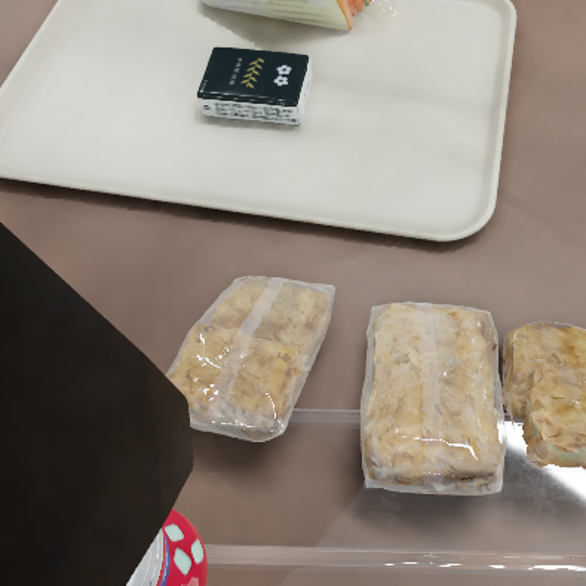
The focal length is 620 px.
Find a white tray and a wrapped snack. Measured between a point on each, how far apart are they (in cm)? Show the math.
White tray: at (100, 67), depth ≈ 49.4 cm
Wrapped snack: at (426, 365), depth ≈ 32.8 cm
Difference in the image plane ≈ 33.1 cm
Depth difference = 49.4 - 32.8 = 16.6 cm
Distance = sqrt(difference in the image plane^2 + depth difference^2) = sqrt(33.1^2 + 16.6^2) = 37.0 cm
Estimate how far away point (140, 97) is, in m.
0.478
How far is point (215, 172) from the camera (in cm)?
44.2
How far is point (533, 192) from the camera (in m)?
0.438
